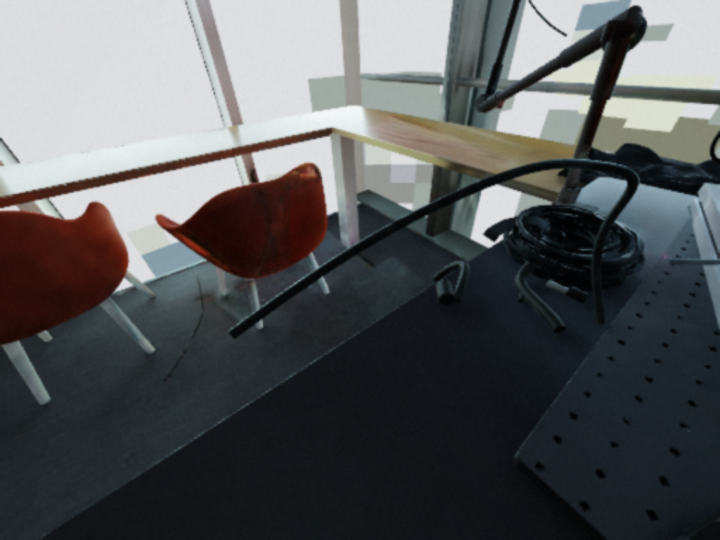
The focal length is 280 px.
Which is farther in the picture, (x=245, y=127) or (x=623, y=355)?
(x=245, y=127)

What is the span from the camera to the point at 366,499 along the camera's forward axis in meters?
0.180

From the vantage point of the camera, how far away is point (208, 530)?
171mm

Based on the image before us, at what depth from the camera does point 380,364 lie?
0.844 ft

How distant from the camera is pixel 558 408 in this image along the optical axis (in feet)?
0.688

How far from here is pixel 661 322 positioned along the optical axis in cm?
26.9

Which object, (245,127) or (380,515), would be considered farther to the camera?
(245,127)

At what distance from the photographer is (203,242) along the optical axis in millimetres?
989

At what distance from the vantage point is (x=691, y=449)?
0.610ft

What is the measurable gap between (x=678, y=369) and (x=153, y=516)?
1.318ft

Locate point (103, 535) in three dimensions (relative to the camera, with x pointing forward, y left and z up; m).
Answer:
(0.172, 0.156, -0.162)

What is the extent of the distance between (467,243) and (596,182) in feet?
4.258

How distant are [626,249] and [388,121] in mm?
1388

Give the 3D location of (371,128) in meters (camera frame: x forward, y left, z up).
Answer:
(1.373, -0.058, 0.689)

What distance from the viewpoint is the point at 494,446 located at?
0.201 metres

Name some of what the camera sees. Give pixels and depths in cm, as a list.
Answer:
- chair [79,255]: 95.9 cm

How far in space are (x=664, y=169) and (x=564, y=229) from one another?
0.654 m

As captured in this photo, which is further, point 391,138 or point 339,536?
point 391,138
